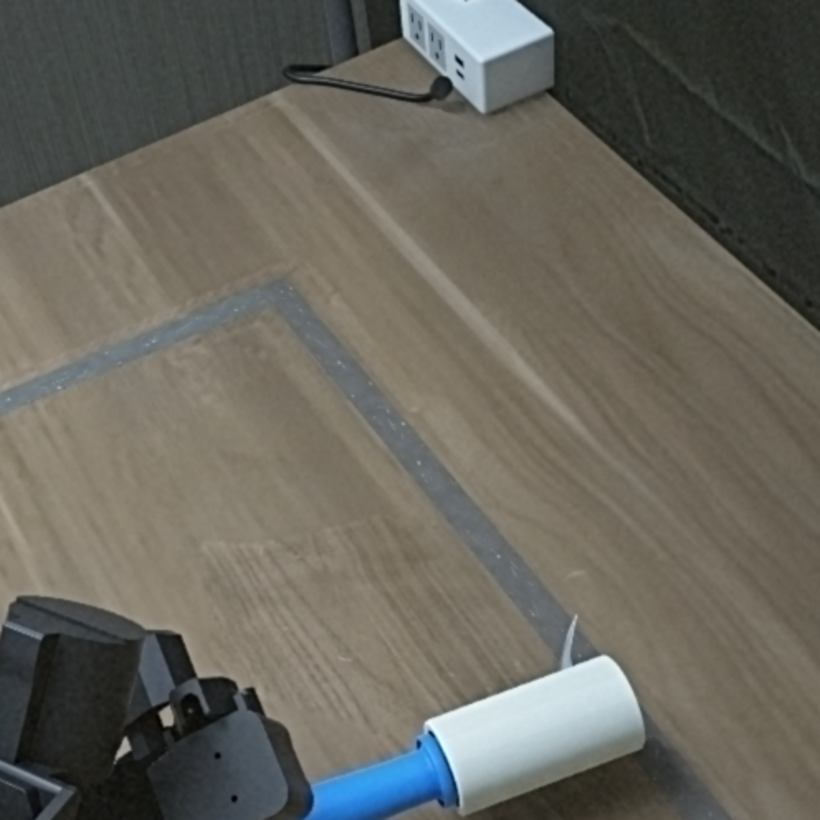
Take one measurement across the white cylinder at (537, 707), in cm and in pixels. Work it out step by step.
Real span ≈ 9.4 cm
Opposite edges: (444, 744), (622, 675)
Span in the image = √((622 − 444)² + (744 − 675)²) = 191 px
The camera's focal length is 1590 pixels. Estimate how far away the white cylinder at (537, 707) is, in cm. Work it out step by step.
Depth = focal length × real span ÷ span in the image = 1590 × 9.4 ÷ 191 = 78.3 cm
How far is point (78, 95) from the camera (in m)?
2.391
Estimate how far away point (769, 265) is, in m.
1.057
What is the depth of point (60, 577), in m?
0.985
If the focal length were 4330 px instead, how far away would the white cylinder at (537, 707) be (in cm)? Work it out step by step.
Depth = focal length × real span ÷ span in the image = 4330 × 9.4 ÷ 191 = 213.1 cm
